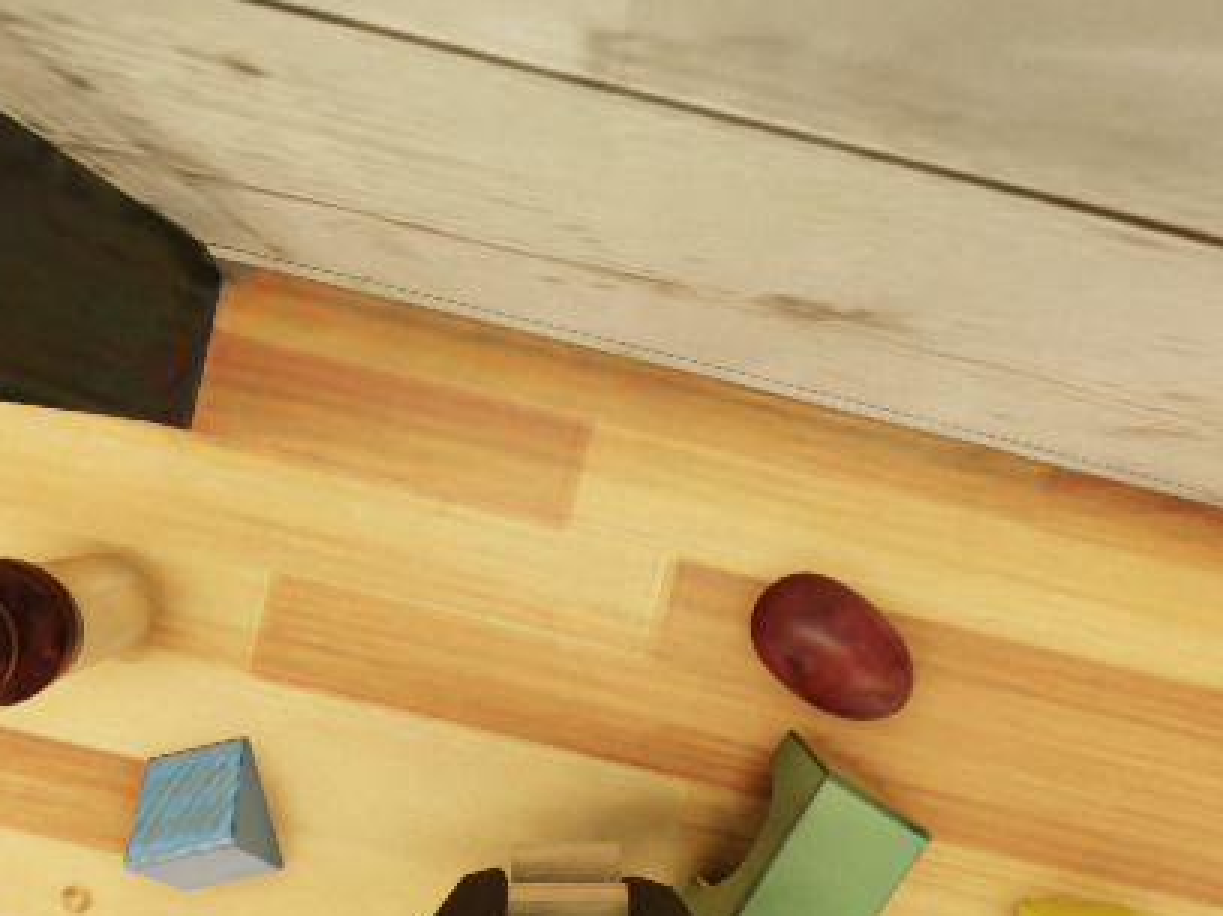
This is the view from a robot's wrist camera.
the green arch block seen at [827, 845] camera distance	0.162 m
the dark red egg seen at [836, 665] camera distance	0.172 m
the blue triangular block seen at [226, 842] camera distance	0.171 m
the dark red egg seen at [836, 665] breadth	0.032 m
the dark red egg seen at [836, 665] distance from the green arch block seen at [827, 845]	0.042 m
